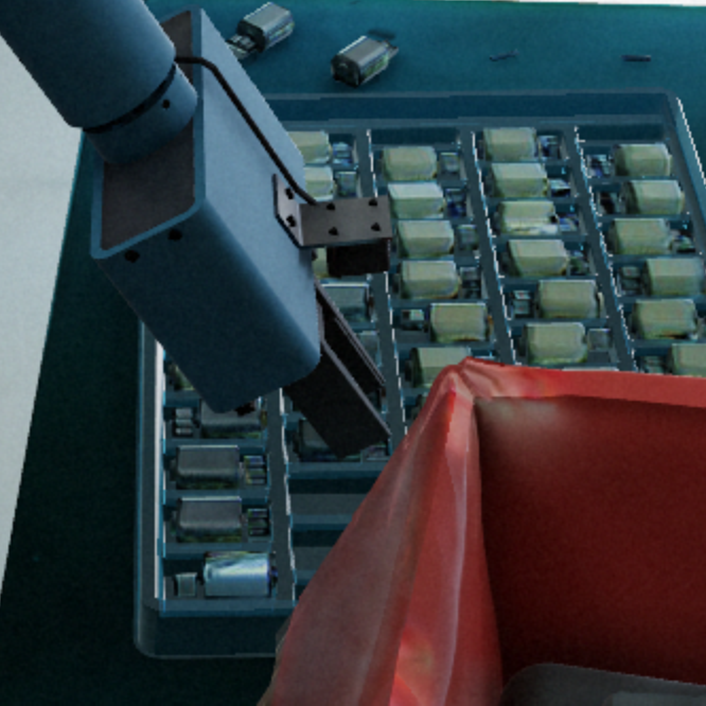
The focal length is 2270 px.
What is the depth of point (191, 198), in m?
0.778
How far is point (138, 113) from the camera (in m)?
0.808
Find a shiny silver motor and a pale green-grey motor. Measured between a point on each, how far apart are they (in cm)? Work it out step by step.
Shiny silver motor: pixel (227, 577), depth ~ 85.5 cm
Pale green-grey motor: pixel (556, 344), depth ~ 96.4 cm
Gap across the image ~ 16.7 cm
Depth gap = 96.4 - 85.5 = 10.9 cm
Straight-line distance = sqrt(gap across the image**2 + depth gap**2) = sqrt(16.7**2 + 10.9**2) = 19.9 cm
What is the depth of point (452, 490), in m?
0.601
